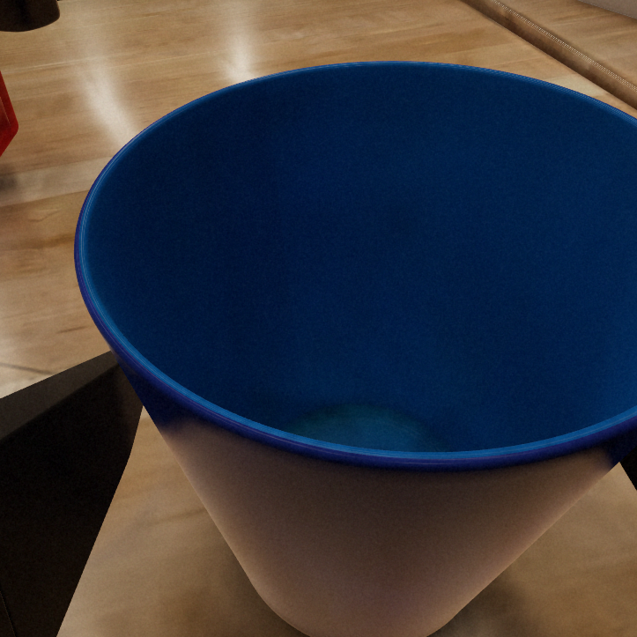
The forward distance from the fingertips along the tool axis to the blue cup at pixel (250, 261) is 1.5 centimeters.
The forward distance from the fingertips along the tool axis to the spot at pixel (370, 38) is 31.1 centimeters.
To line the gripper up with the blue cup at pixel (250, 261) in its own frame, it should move 2.3 centimeters left and 1.7 centimeters up.
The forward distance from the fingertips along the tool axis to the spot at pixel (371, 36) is 31.4 centimeters.
